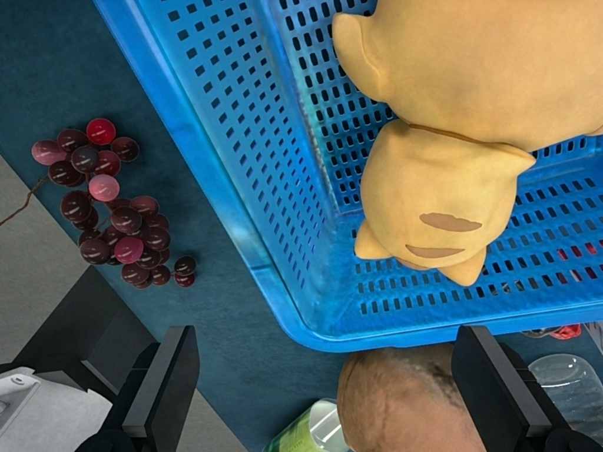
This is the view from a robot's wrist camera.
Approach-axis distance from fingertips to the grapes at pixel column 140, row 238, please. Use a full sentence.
The axial distance from the jaws to the grapes is 13.9 centimeters.
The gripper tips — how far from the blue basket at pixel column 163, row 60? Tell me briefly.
The blue basket sits 12.1 centimeters from the gripper's fingertips.
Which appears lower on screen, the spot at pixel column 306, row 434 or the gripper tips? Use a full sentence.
In the photo, the spot at pixel column 306, row 434 appears lower than the gripper tips.
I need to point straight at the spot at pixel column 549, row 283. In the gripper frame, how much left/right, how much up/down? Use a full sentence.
Move the gripper 20.3 centimeters to the right and 9.3 centimeters down.
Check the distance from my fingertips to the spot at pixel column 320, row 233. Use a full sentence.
Distance from the claw tips to the spot at pixel column 320, row 233 is estimated at 15.4 centimeters.
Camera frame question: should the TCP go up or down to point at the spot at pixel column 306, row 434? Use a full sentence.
In the camera picture, the jaws need to travel toward the spot at pixel column 306, row 434 by going down.
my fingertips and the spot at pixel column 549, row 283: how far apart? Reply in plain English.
Straight-line range from the fingertips to the spot at pixel column 549, row 283: 27.8 centimeters.
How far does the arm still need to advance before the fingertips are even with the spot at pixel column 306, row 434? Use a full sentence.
The spot at pixel column 306, row 434 lies ahead of the gripper tips, along the gripper axis, by 19.6 centimeters.
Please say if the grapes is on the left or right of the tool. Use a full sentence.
With respect to the fingers, the grapes are located on the left.
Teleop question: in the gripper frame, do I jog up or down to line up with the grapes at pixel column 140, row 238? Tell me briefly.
You'd move down.
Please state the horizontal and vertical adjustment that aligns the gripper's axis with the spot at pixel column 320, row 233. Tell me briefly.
Go 0.6 centimeters to the right and 3.7 centimeters down.
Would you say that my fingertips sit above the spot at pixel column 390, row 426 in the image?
Yes.
